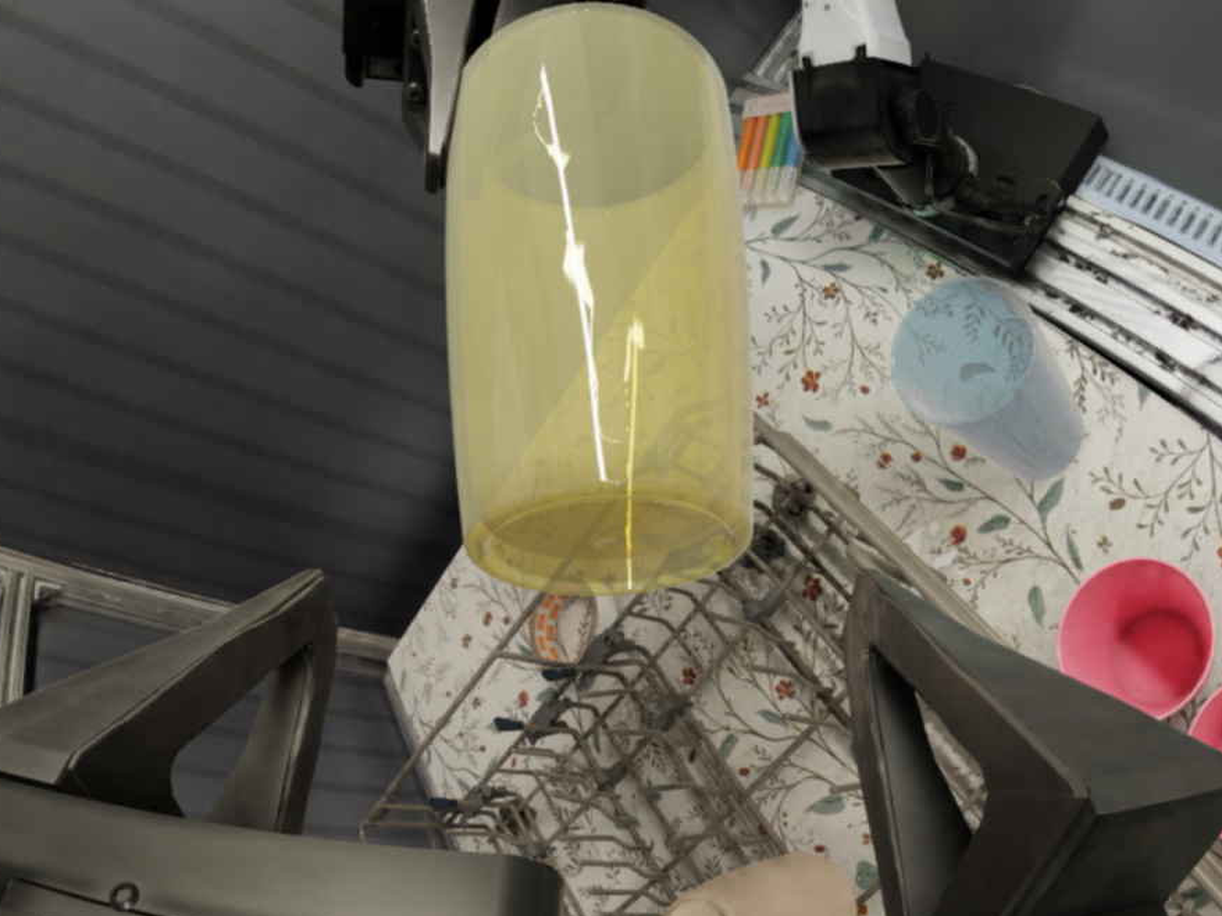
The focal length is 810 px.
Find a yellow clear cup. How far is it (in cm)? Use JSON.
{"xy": [556, 246], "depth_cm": 16.2}
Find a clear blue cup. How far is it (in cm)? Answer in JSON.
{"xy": [980, 366], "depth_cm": 46.7}
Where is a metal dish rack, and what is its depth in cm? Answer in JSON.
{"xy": [927, 584], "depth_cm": 34.9}
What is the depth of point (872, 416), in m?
0.577
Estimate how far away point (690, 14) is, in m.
0.713
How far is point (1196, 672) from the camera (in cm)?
36.5
